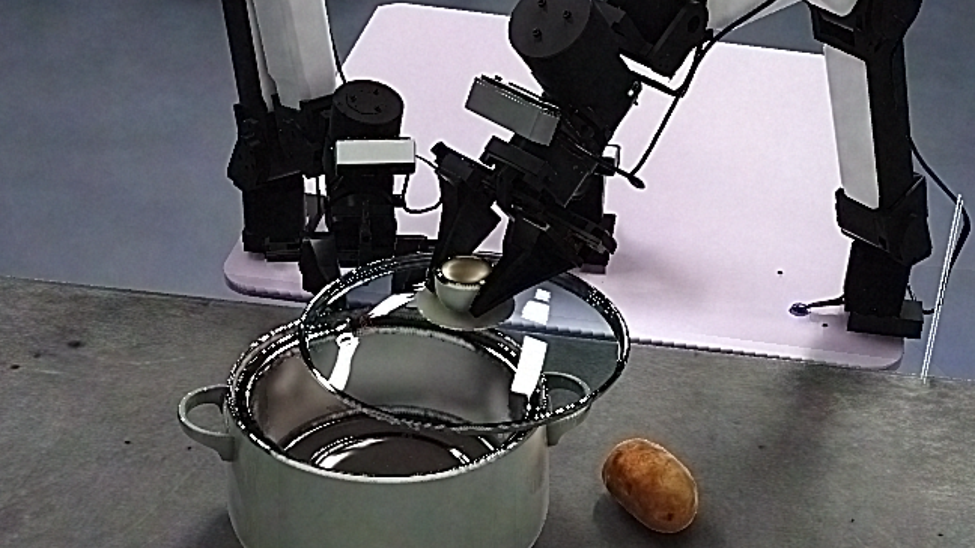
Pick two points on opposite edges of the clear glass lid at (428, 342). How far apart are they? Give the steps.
Physical size ≈ 23.5 cm
Edge pixels: (298, 342), (630, 342)
Apparent size = 630 - 298 = 332 px
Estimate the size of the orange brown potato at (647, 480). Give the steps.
Physical size ≈ 8.8 cm
Edge pixels: (612, 449), (691, 520)
Apparent size = √((691 - 612)² + (520 - 449)²) = 106 px
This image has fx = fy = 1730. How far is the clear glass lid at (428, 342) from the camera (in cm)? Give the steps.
Depth = focal length · physical size / apparent size = 1730 · 23.5 / 332 = 122.5 cm
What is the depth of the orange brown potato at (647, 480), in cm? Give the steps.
Depth = focal length · physical size / apparent size = 1730 · 8.8 / 106 = 143.6 cm
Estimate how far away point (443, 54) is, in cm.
212.2
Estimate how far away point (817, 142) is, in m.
2.02
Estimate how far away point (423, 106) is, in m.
2.00
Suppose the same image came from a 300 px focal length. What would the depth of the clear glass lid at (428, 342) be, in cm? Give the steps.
Depth = focal length · physical size / apparent size = 300 · 23.5 / 332 = 21.2 cm
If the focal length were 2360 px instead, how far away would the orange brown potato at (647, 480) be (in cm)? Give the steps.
Depth = focal length · physical size / apparent size = 2360 · 8.8 / 106 = 195.9 cm
